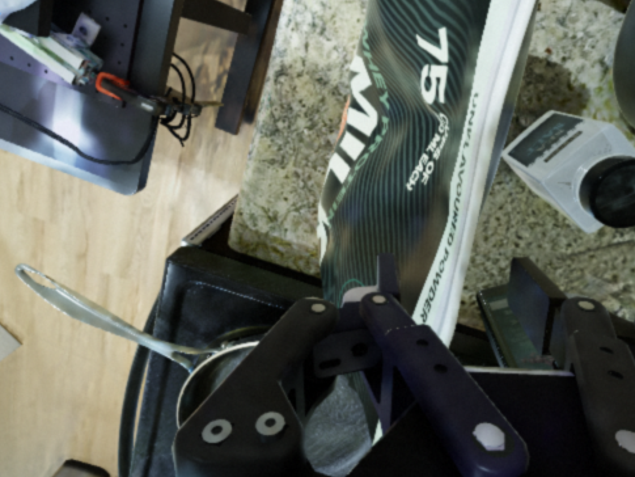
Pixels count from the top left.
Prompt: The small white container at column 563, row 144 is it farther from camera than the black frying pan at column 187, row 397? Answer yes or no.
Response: no

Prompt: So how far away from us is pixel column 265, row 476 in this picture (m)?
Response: approximately 0.074 meters

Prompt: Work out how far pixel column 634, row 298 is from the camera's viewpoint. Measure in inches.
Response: approximately 18.8 inches

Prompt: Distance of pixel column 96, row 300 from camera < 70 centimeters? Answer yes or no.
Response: no

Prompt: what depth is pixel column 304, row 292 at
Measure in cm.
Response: approximately 51.0 centimeters

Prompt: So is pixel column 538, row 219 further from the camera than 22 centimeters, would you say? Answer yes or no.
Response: yes

